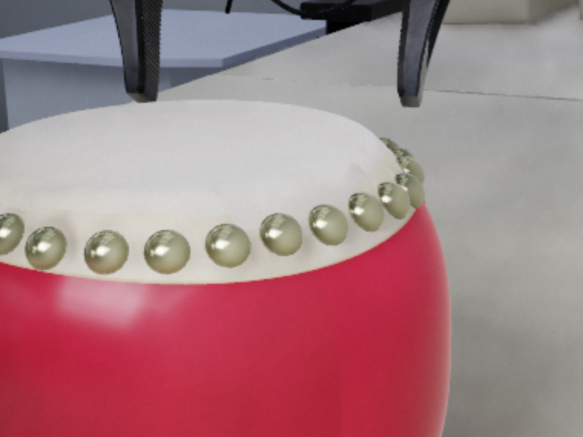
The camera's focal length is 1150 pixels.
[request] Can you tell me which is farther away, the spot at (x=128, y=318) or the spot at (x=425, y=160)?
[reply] The spot at (x=425, y=160) is further away.
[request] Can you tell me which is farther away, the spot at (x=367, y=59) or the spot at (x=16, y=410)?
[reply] The spot at (x=367, y=59) is further away.
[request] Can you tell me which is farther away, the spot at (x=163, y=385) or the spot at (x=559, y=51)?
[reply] The spot at (x=559, y=51) is further away.
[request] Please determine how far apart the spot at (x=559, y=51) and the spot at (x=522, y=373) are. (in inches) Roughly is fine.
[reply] Looks like 27 in.
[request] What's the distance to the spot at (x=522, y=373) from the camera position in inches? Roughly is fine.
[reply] Estimated at 16 in.
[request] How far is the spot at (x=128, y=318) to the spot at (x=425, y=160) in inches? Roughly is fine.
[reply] ~19 in
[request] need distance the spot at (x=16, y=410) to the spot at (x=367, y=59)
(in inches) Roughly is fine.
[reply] Roughly 33 in.
